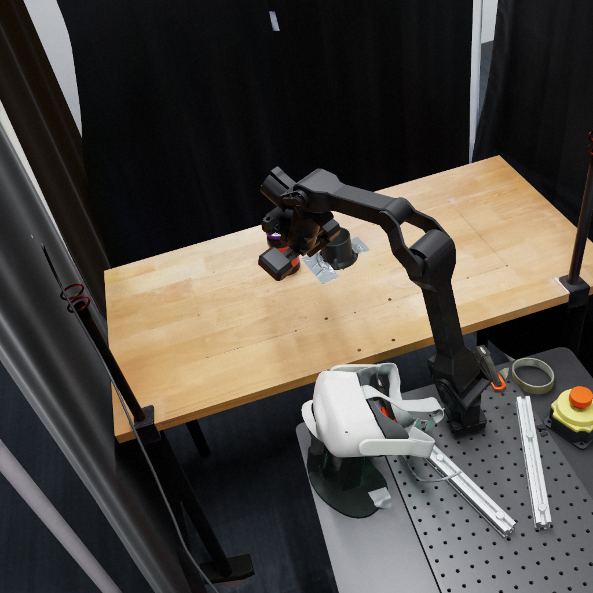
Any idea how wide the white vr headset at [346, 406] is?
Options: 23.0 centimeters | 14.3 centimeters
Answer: 23.0 centimeters
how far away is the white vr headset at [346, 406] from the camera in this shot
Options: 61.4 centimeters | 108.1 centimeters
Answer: 108.1 centimeters
